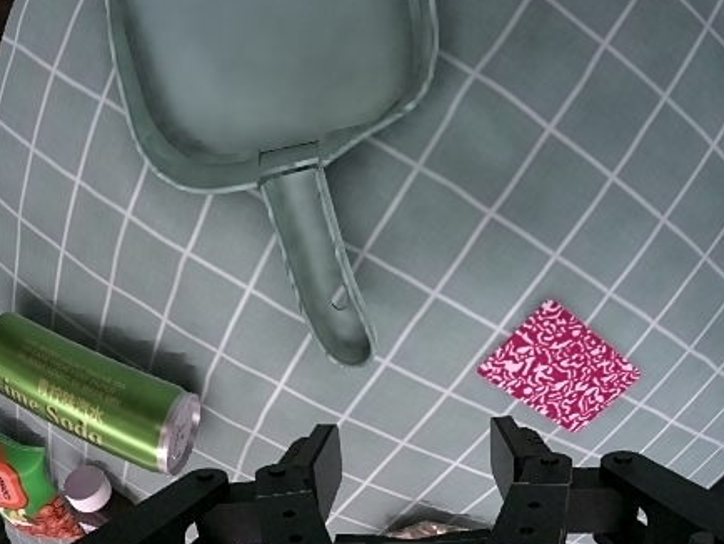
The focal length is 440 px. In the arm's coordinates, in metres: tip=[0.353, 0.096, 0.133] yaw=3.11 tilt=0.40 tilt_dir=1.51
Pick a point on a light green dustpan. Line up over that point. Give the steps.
Light green dustpan: at (306, 45)
Where the gripper would land: (414, 327)
Error right in the image ≈ -0.039 m
Error up in the image ≈ 0.135 m
Image right, in the arm's axes = (cos(yaw), sin(yaw)) = (cos(3.11), sin(3.11)) = (-1.000, 0.032)
Image up, in the arm's axes = (-sin(yaw), cos(yaw)) = (-0.032, -1.000)
Move = error right * image right + error up * image up = -0.039 * (-1.000, 0.032) + 0.135 * (-0.032, -1.000) = (0.035, -0.136) m
Goal = tip + move = (0.353, 0.096) + (0.035, -0.136) = (0.388, -0.040) m
Distance to move = sqrt(0.035^2 + (-0.136)^2) = 0.140 m
Lined up before the move (within 0.02 m)? 0.140 >= 0.02, so no
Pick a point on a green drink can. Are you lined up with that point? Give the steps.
Green drink can: at (114, 396)
Where the gripper would land: (414, 327)
Error right in the image ≈ -0.160 m
Error up in the image ≈ -0.021 m
Image right, in the arm's axes = (cos(yaw), sin(yaw)) = (cos(3.11), sin(3.11)) = (-1.000, 0.032)
Image up, in the arm's axes = (-sin(yaw), cos(yaw)) = (-0.032, -1.000)
Move = error right * image right + error up * image up = -0.160 * (-1.000, 0.032) + (-0.021) * (-0.032, -1.000) = (0.161, 0.016) m
Goal = tip + move = (0.353, 0.096) + (0.161, 0.016) = (0.514, 0.112) m
Distance to move = sqrt(0.161^2 + 0.016^2) = 0.162 m
Lined up (within 0.02 m)? 0.162 >= 0.02, so no
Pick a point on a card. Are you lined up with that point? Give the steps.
Card: at (568, 387)
Where the gripper would land: (414, 327)
Error right in the image ≈ 0.085 m
Error up in the image ≈ -0.045 m
Image right, in the arm's axes = (cos(yaw), sin(yaw)) = (cos(3.11), sin(3.11)) = (-1.000, 0.032)
Image up, in the arm's axes = (-sin(yaw), cos(yaw)) = (-0.032, -1.000)
Move = error right * image right + error up * image up = 0.085 * (-1.000, 0.032) + (-0.045) * (-0.032, -1.000) = (-0.084, 0.048) m
Goal = tip + move = (0.353, 0.096) + (-0.084, 0.048) = (0.269, 0.144) m
Distance to move = sqrt((-0.084)^2 + 0.048^2) = 0.097 m
Lined up (within 0.02 m)? 0.097 >= 0.02, so no
